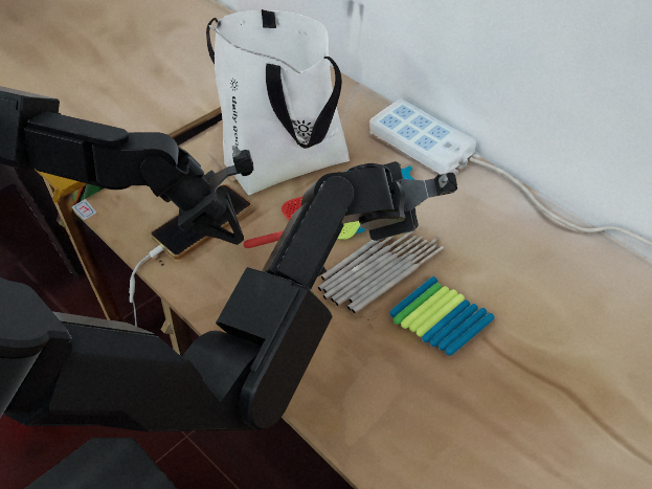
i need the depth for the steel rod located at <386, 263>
Around 124.0 cm.
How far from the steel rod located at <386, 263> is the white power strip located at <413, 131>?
Around 31.4 cm.
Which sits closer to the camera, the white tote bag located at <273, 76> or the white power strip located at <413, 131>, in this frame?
The white tote bag.
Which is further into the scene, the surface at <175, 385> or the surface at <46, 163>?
The surface at <46, 163>.
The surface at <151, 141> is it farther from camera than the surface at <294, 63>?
No.
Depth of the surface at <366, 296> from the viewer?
Around 119.6 cm.
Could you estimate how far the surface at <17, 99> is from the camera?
Around 106.9 cm.
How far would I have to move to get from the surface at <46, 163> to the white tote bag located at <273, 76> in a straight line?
Around 35.8 cm.
